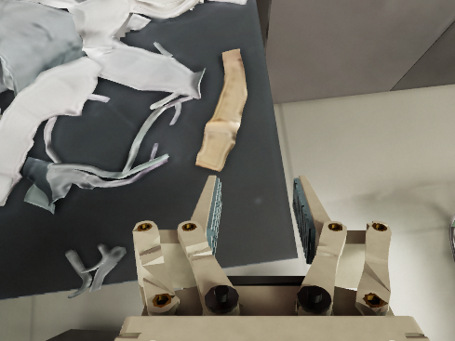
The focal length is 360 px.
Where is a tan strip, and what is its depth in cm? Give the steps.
Position in the image: (231, 121)
Opposite edges: (211, 169), (240, 54)
Apparent span = sqrt((240 - 211)^2 + (169 - 54)^2) = 119 px
Actual span: about 13.1 cm
Distance = focal length * actual span / apparent span = 360 * 13.1 / 119 = 39.6 cm
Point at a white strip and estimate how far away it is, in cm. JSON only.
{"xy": [18, 133], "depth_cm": 37.7}
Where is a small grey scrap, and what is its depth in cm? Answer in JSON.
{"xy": [72, 255], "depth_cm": 34.7}
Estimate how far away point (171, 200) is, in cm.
36.8
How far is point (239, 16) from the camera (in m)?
0.433
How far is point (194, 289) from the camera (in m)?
0.121
